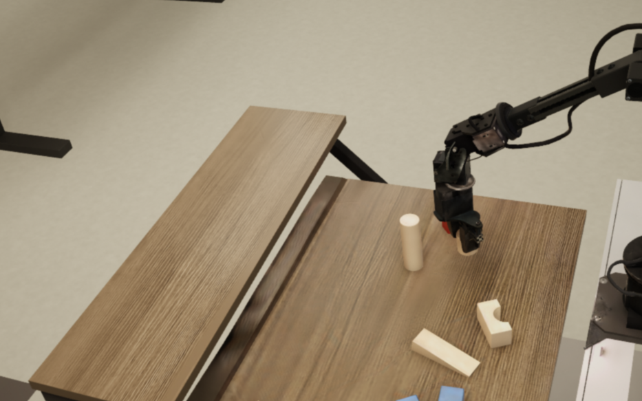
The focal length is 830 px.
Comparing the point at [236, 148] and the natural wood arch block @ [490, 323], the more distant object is the point at [236, 148].
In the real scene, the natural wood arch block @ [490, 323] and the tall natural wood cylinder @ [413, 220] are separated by 0.6 feet, point to point.
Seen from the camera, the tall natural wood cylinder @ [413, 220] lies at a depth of 4.0 feet.
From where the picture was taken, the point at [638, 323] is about 3.6 feet away.
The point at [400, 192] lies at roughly 4.7 feet from the camera.
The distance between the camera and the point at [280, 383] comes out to 3.7 feet.
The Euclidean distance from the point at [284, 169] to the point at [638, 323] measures 1.8 feet.
